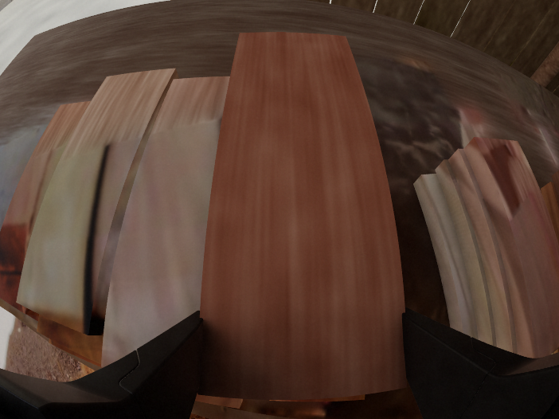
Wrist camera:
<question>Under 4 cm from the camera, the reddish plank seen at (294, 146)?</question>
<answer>No.</answer>
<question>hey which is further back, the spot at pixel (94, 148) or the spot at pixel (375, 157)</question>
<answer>spot at pixel (94, 148)</answer>
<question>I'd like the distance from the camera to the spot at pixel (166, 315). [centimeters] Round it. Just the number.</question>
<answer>11</answer>
